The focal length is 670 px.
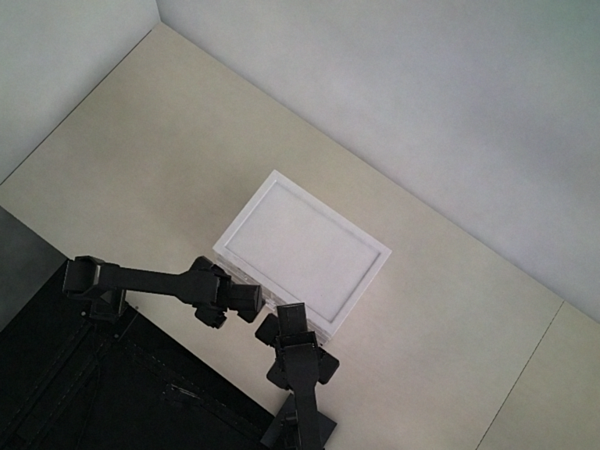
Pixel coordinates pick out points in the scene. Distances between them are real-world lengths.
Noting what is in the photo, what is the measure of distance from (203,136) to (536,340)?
106.7 cm

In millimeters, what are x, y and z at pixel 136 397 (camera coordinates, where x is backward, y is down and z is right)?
(-1704, 437, -415)

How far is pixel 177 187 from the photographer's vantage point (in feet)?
6.10

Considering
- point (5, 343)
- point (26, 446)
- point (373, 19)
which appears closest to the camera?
point (373, 19)

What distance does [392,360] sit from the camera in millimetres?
1752

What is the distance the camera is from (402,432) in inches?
67.01

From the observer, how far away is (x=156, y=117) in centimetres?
191.6

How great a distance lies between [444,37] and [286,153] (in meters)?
0.75

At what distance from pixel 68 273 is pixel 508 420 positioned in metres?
1.14

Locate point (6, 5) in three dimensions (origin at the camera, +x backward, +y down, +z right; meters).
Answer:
(-1.425, -0.465, -0.622)

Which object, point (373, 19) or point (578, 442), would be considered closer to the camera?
point (373, 19)

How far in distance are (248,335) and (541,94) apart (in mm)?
949

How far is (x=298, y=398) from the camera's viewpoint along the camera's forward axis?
1.24 m

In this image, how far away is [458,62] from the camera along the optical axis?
126.5 cm

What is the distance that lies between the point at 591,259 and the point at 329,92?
745 millimetres

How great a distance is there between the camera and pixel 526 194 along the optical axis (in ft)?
4.93

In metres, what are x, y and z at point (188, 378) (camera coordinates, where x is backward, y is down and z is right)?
(-2.253, 0.515, -0.373)

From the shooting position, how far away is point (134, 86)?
76.41 inches

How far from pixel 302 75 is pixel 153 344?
4.080 feet

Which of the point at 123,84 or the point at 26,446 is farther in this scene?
the point at 123,84

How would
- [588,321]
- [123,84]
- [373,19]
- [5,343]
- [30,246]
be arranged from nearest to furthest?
[373,19] < [588,321] < [123,84] < [30,246] < [5,343]

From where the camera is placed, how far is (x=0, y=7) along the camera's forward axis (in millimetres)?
1413

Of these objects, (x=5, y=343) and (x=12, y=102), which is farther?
(x=5, y=343)
